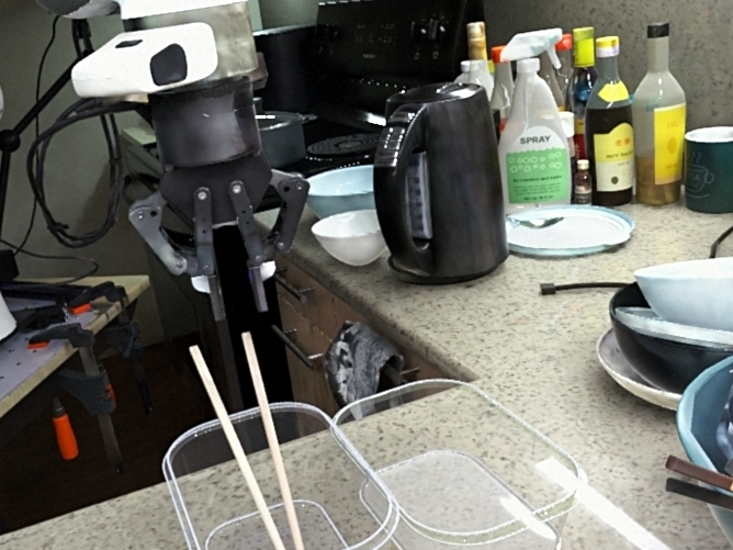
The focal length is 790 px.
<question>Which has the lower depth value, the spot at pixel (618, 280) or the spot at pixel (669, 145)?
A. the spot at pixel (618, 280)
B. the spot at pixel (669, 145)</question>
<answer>A</answer>
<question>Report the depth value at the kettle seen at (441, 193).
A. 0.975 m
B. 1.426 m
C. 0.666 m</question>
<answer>A</answer>
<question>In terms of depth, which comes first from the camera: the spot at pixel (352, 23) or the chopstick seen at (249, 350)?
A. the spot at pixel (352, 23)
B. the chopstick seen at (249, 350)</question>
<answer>B</answer>
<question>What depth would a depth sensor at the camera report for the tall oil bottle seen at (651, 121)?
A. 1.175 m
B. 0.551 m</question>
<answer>A</answer>
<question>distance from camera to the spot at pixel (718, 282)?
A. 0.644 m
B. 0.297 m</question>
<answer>A</answer>
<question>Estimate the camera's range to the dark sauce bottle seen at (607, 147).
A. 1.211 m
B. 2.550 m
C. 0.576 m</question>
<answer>A</answer>
